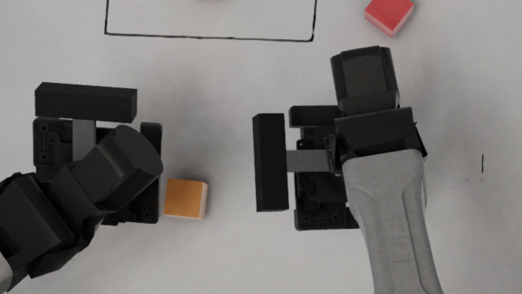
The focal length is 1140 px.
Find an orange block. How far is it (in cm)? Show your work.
Location: (182, 205)
Endpoints: (183, 217), (187, 179)
Size in the image = sqrt((187 - 183)^2 + (217 - 179)^2) = 38 px
Real size: about 4.2 cm
Distance = focal length * real size / size in the image = 1140 * 4.2 / 38 = 126.0 cm
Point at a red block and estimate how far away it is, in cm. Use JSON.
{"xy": [392, 17], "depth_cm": 128.3}
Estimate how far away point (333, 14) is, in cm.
133.1
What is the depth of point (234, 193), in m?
1.296
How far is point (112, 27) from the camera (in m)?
1.350
